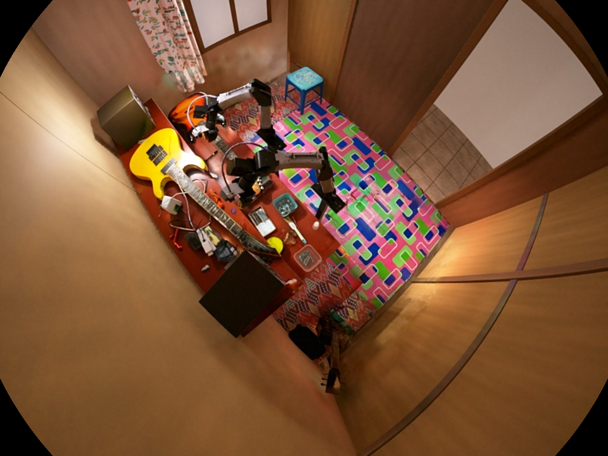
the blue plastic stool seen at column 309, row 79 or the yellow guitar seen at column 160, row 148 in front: the yellow guitar
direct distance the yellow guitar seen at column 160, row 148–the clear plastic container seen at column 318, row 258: 994 mm
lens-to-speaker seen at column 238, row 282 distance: 659 mm
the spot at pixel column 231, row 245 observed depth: 913 mm
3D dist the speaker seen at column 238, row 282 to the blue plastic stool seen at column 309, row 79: 2142 mm
